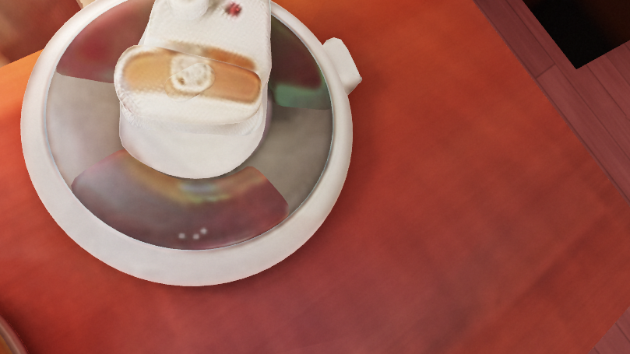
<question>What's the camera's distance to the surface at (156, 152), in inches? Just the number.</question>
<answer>9.5</answer>
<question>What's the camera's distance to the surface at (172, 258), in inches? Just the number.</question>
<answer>9.7</answer>
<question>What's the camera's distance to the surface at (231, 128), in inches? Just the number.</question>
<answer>9.9</answer>
